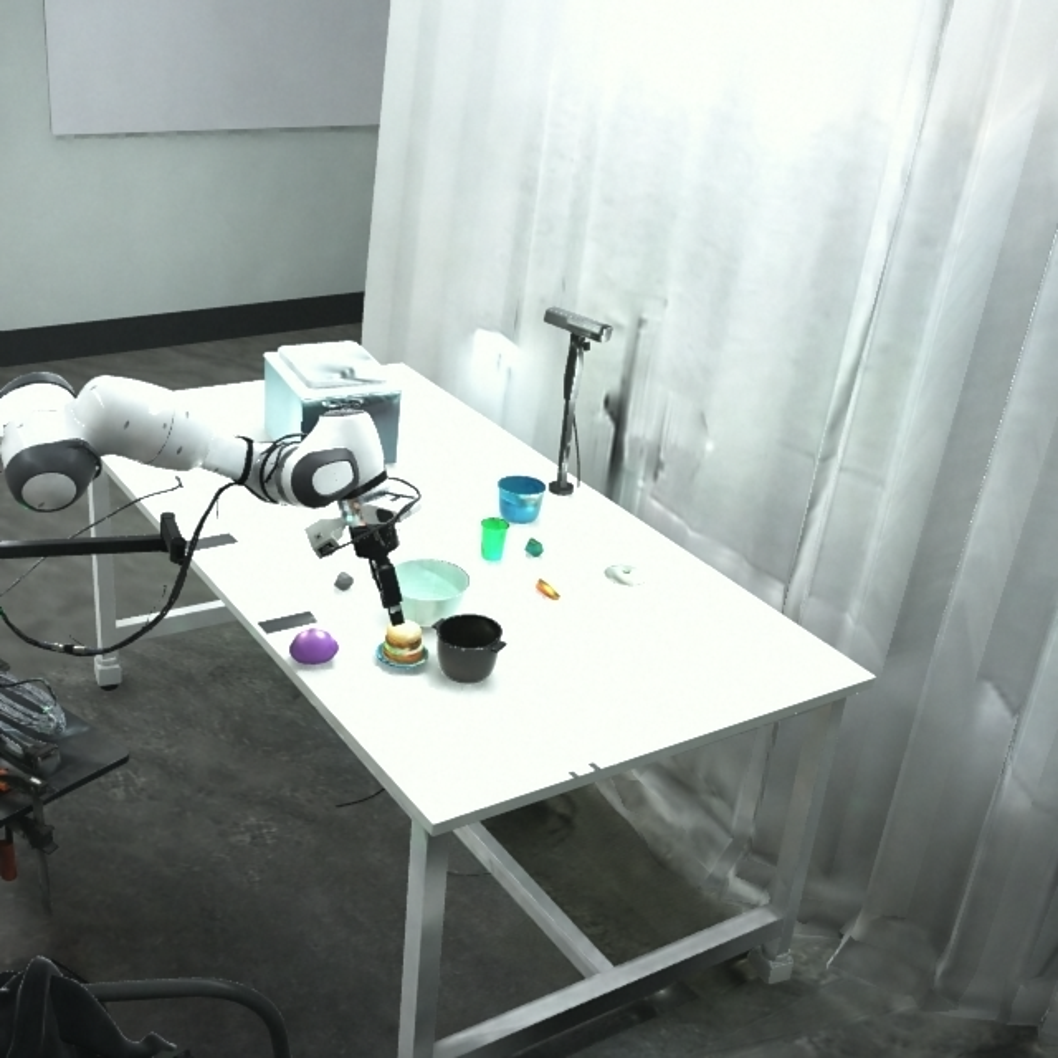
### Could you tell me the width of the blue pot at pixel (511,493)?
0.10 m or so.

### What does the black pot at pixel (458,657) measure across?
0.12 m, roughly.

### i need the depth for the blue pot at pixel (511,493)
That's 2.99 m.

### Distance of the blue pot at pixel (511,493) relative to the purple fruit at pixel (314,638)?
About 0.72 m.

### What's the straight distance from the black chair at pixel (276,1022) over to the black pot at pixel (458,657)?
They're about 0.69 m apart.

